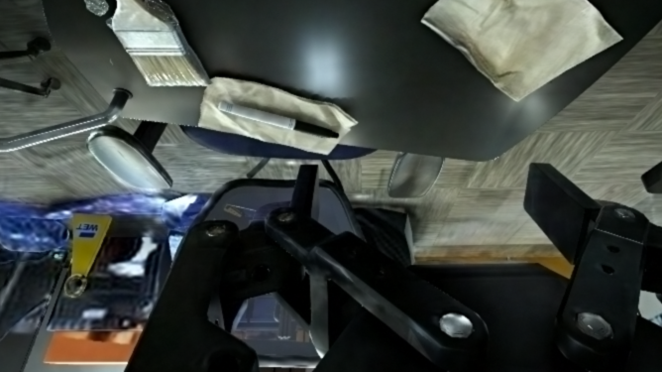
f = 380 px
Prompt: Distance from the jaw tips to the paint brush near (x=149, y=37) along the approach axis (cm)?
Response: 17.6

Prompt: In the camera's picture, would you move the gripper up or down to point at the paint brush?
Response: up

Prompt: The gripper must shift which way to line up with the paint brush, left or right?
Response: left

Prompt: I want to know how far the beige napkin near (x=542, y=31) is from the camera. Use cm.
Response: 33.3

